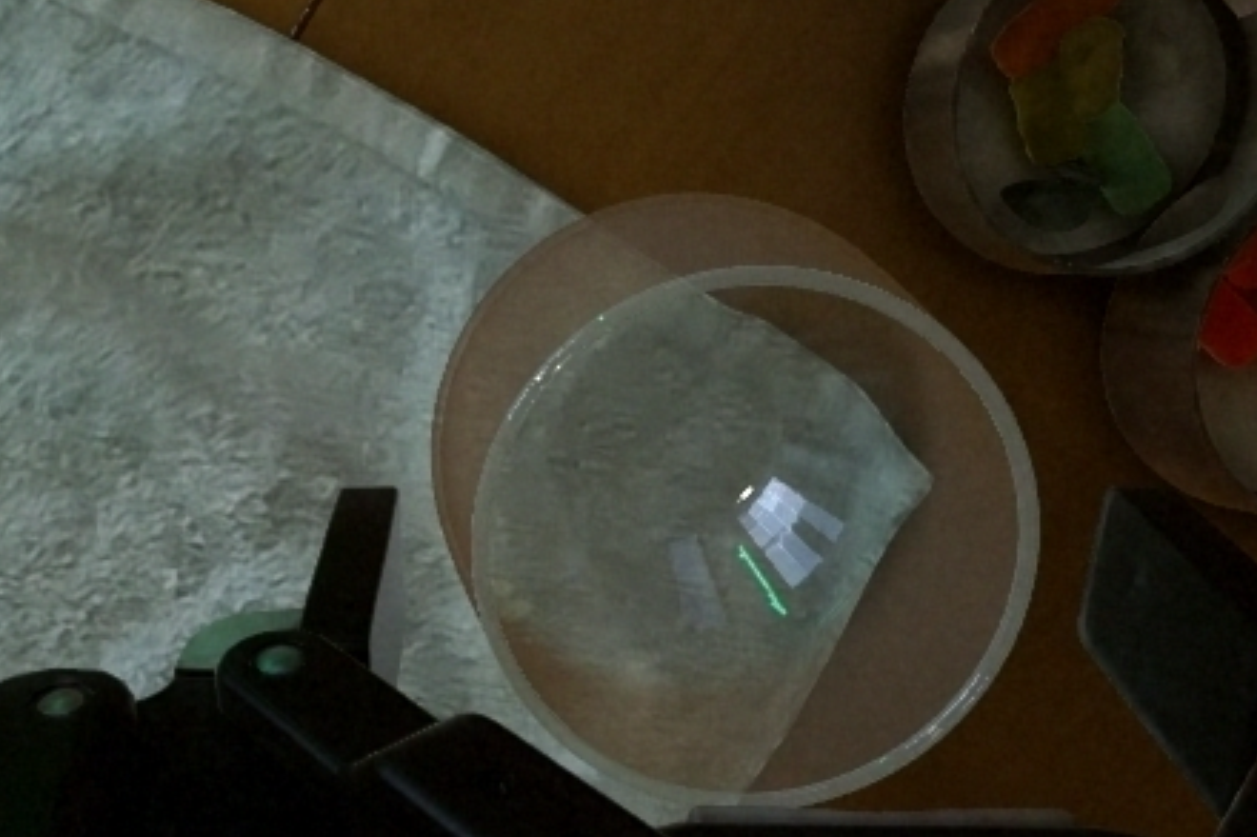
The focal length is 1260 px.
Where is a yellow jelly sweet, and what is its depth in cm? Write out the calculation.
Pixel: (1098, 38)
Opposite edges: (1092, 17), (1092, 119)
Apparent size = 119 - 17 = 102 px
Actual size ≈ 1.8 cm
Depth = focal length * actual size / apparent size = 1260 * 1.8 / 102 = 22.2 cm
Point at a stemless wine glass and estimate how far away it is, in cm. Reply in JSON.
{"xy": [724, 544], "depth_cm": 25.6}
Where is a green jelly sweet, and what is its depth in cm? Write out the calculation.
Pixel: (1138, 175)
Opposite edges: (1097, 117), (1150, 207)
Apparent size = sqrt((1150 - 1097)^2 + (207 - 117)^2) = 104 px
Actual size ≈ 2.0 cm
Depth = focal length * actual size / apparent size = 1260 * 2.0 / 104 = 24.2 cm
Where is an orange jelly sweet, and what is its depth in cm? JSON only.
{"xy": [1021, 32], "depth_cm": 23.6}
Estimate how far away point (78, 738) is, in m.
0.104
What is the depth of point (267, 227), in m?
0.259
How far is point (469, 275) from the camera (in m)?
0.256
